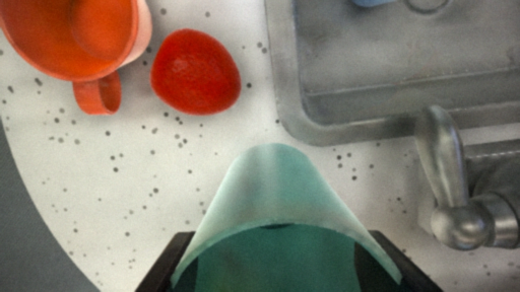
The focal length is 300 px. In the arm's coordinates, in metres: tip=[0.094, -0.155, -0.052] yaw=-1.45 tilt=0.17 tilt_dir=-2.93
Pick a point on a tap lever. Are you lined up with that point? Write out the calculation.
Tap lever: pixel (452, 216)
Going straight down, the gripper lands at: (270, 199)
Offset right in the image ≈ 0.089 m
Offset up in the image ≈ -0.018 m
Image right, in the arm's axes = (cos(yaw), sin(yaw)) = (cos(-1.45), sin(-1.45)) = (0.121, -0.993)
Image up, in the arm's axes = (-sin(yaw), cos(yaw)) = (0.993, 0.121)
Move = offset right * image right + offset up * image up = 0.089 * (0.121, -0.993) + (-0.018) * (0.993, 0.121) = (-0.007, -0.091) m
Target = tip + move = (0.094, -0.155) + (-0.007, -0.091) = (0.087, -0.246) m
Length of the move = sqrt((-0.007)^2 + (-0.091)^2) = 0.091 m
Lined up (within 0.02 m)? 0.091 >= 0.02, so no
